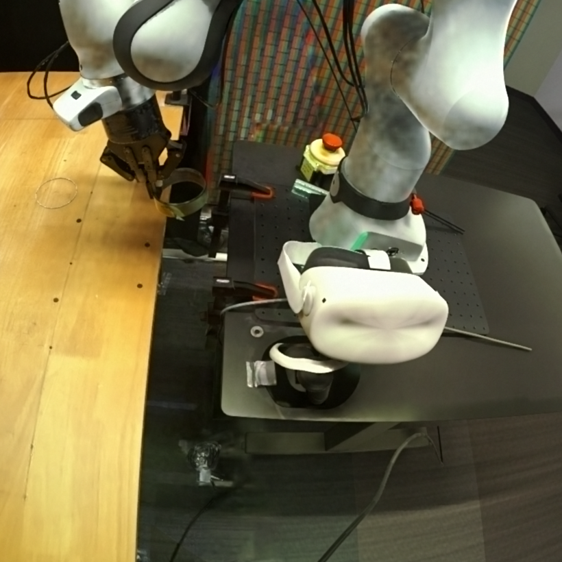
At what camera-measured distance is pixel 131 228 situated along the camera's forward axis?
2.170 ft

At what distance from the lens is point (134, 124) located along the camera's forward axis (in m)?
0.459

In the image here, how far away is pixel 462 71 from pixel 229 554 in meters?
1.352

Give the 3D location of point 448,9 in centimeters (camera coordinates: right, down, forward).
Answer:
(18.4, -28.0, 35.1)

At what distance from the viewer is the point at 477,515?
135.4 centimetres

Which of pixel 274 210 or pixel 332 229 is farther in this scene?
pixel 274 210

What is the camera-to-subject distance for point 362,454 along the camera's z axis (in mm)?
1410

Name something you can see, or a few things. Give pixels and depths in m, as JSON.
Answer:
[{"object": "white vr headset", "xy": [371, 320], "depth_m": 0.436}, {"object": "vr hand controller", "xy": [317, 384], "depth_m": 0.503}]

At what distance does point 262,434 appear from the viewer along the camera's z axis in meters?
1.273

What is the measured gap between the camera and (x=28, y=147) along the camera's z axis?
712 millimetres

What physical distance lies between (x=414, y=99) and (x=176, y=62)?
0.267m

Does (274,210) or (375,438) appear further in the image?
(375,438)

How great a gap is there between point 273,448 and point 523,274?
88.8 centimetres

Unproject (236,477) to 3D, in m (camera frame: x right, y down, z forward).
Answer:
(-0.136, 0.647, 1.265)

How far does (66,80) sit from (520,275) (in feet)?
3.933

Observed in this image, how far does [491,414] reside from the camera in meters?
0.643

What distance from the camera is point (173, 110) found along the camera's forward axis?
2.861 feet

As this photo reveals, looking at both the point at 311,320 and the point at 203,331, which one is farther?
the point at 203,331
